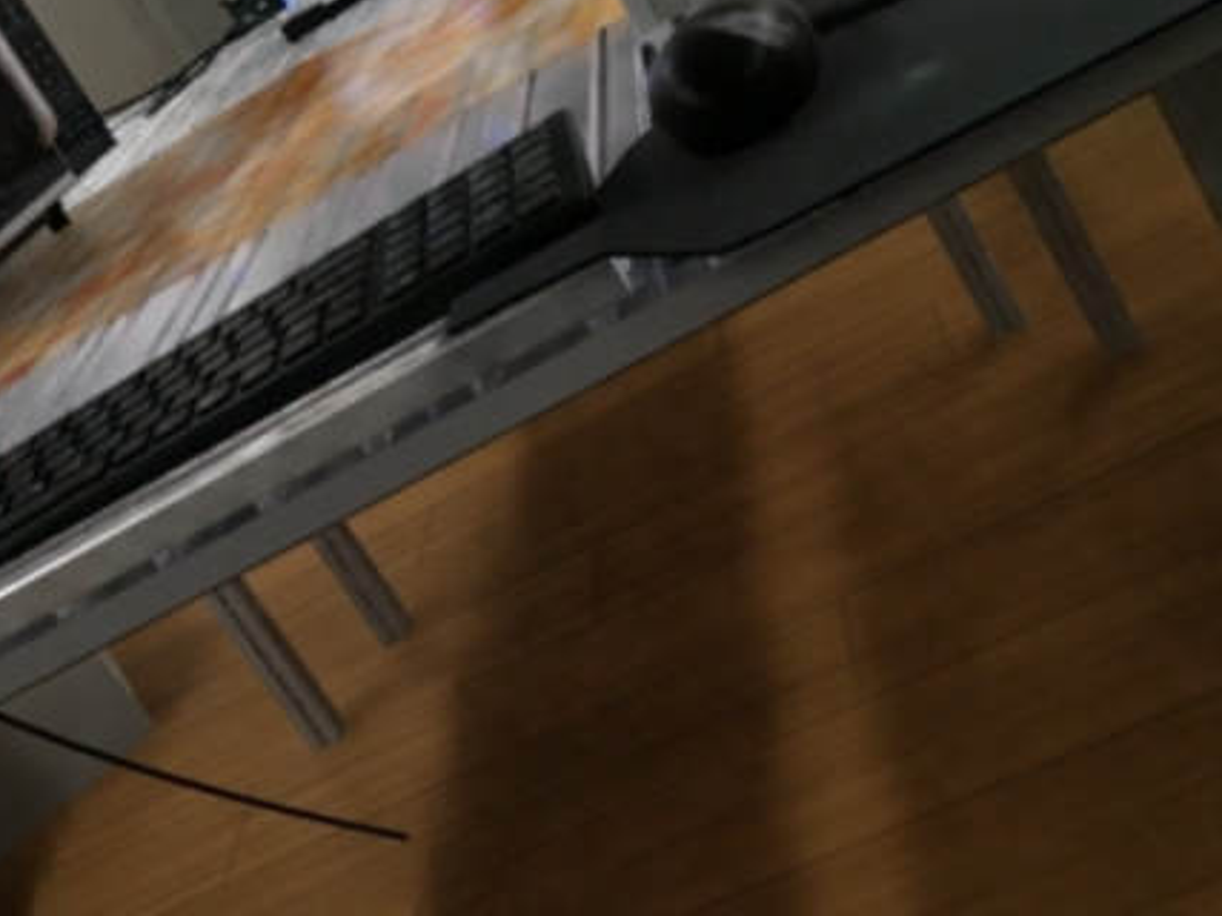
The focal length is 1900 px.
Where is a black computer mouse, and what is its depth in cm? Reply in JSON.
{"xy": [751, 38], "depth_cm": 60.1}
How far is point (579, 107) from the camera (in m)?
0.814
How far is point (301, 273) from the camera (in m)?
0.734
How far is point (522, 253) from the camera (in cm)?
62.4
